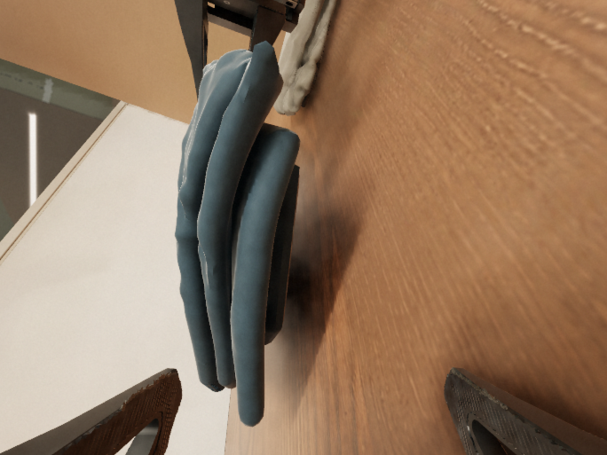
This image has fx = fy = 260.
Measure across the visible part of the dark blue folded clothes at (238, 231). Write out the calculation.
Real span ≈ 7.1 cm
Edges: (175, 225), (292, 237)
Span in the image = √((292 − 175)² + (237 − 225)²) = 118 px
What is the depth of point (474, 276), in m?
0.102
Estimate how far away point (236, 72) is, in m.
0.099
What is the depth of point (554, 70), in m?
0.093
